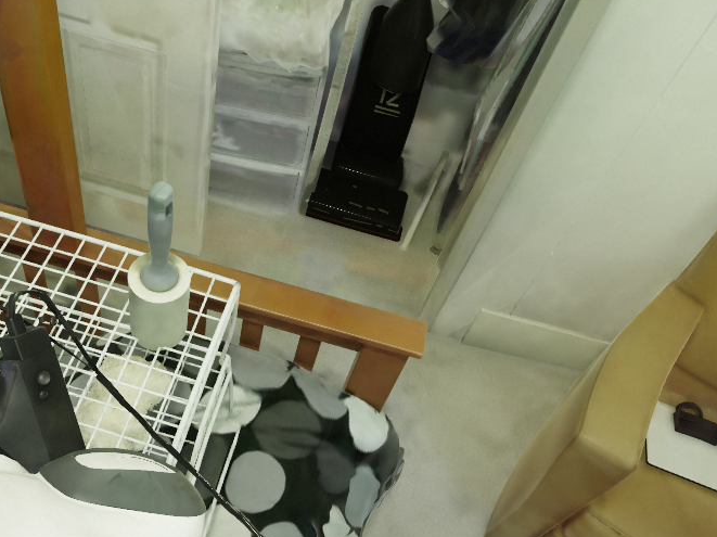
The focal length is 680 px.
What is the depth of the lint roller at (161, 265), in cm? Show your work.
Real span ~ 5.6 cm
Edges: (131, 265), (187, 265)
Apparent span = 187 - 131 = 56 px
Depth = focal length * real span / apparent span = 680 * 5.6 / 56 = 68.0 cm
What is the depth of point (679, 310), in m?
1.63
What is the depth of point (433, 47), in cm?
202.5
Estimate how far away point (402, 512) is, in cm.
184.2
